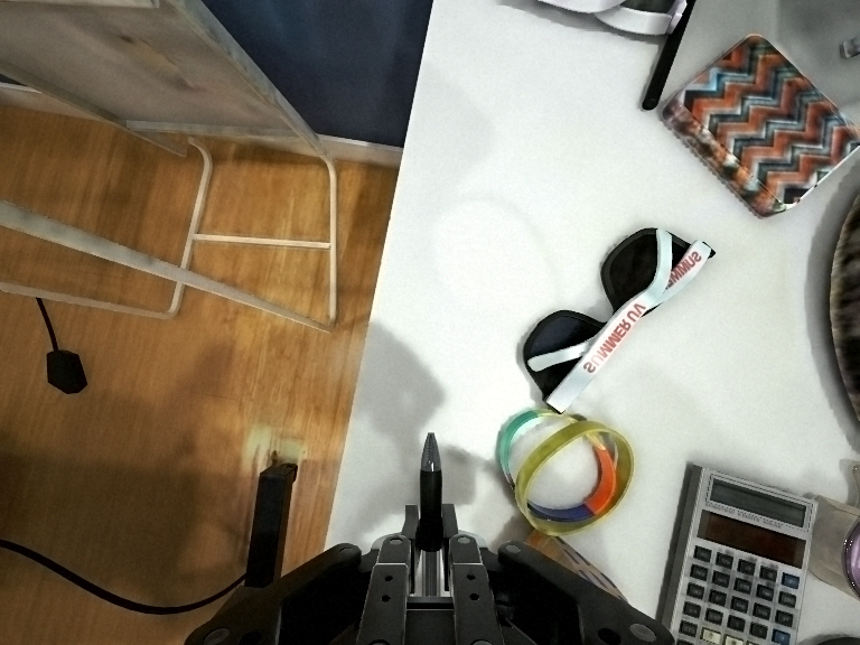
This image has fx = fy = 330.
<question>Where do I need to move, side to side and up and down, to be pointing at the patterned case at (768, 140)?
1: 221mm to the left; 231mm down 2: 221mm to the left; 231mm up 3: 221mm to the right; 231mm up 4: 221mm to the right; 231mm down</question>
<answer>3</answer>
<question>The gripper should point straight at the black white eyewear at (548, 358). How far must it move in each in-plane direction?
1: 70mm to the right; 89mm down 2: 70mm to the left; 89mm up 3: 70mm to the right; 89mm up 4: 70mm to the left; 89mm down</question>
<answer>3</answer>
<question>Is the coloured ring at (582, 514) on the gripper's right or left side?
1: right 2: left</question>
<answer>1</answer>
